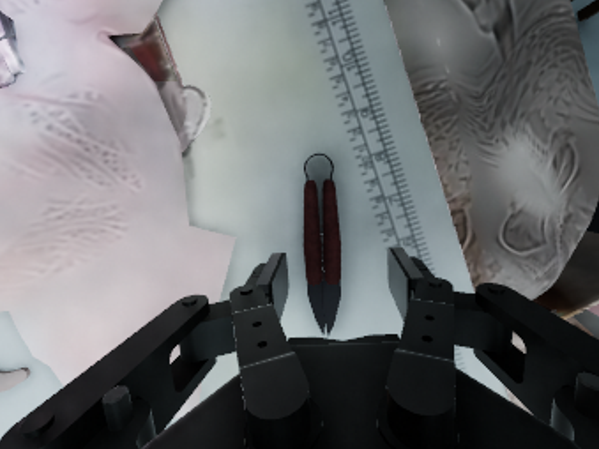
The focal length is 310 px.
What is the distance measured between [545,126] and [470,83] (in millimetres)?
82

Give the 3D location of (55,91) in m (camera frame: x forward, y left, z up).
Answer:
(0.169, 0.129, 0.073)

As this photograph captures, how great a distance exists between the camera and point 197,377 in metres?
0.107

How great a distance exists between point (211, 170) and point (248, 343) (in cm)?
12.1

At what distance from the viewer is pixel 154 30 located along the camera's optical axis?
0.165m

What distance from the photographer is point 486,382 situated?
0.185 metres

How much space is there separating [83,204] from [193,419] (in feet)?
0.497

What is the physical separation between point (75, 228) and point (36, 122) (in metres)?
0.057

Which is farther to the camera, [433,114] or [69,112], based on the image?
[433,114]

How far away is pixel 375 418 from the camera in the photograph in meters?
0.062

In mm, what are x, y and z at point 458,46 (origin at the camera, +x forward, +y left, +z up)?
(263, -148, 166)

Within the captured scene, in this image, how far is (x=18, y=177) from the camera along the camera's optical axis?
162 mm

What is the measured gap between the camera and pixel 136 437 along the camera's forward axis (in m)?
0.073

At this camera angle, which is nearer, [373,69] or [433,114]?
[373,69]

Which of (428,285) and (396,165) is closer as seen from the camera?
(428,285)

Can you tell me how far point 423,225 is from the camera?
6.74 inches

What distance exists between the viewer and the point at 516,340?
0.440 metres

